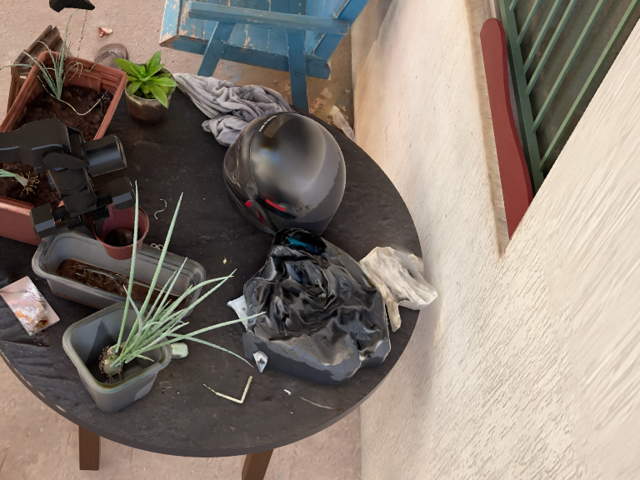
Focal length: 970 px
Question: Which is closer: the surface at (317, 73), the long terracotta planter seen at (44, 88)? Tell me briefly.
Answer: Going with the long terracotta planter seen at (44, 88).

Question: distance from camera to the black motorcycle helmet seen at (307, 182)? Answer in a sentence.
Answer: The depth is 201 cm.

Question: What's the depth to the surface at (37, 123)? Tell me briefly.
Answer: Somewhere near 161 cm.

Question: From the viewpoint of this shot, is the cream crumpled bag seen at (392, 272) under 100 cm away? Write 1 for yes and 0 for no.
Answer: 0

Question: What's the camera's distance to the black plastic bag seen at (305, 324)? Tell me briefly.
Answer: 195 cm.

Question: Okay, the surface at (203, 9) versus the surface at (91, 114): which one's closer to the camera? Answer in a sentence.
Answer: The surface at (91, 114) is the nearer one.

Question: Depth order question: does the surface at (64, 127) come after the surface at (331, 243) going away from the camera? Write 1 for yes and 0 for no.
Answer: 0

